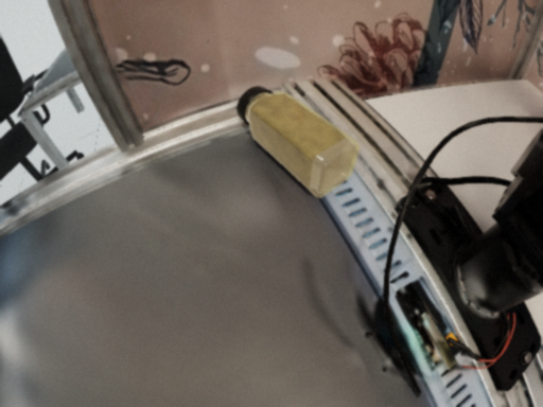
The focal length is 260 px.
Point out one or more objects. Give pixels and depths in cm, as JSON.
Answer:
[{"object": "clear jar", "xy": [288, 140], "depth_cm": 20.0}]

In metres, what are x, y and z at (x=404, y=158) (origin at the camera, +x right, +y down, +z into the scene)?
(0.142, -0.048, 0.249)

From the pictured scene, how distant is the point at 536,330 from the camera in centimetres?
12.3

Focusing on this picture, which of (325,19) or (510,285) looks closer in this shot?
(510,285)

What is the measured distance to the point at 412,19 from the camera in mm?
292

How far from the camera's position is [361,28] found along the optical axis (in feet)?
0.942

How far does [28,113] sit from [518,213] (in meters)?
0.920

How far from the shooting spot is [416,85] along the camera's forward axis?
16.33 inches

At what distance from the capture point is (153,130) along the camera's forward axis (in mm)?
285

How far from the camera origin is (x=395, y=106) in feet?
1.004

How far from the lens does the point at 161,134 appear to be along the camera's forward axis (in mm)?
280

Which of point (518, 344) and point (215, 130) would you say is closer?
point (518, 344)

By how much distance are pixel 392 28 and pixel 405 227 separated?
31.0 cm

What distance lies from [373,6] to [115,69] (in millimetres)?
333

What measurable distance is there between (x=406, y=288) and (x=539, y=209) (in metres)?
0.118

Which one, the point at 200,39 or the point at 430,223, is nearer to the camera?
the point at 430,223

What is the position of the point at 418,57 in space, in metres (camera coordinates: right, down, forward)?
(0.263, -0.261, 0.361)

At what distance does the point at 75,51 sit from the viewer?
157mm
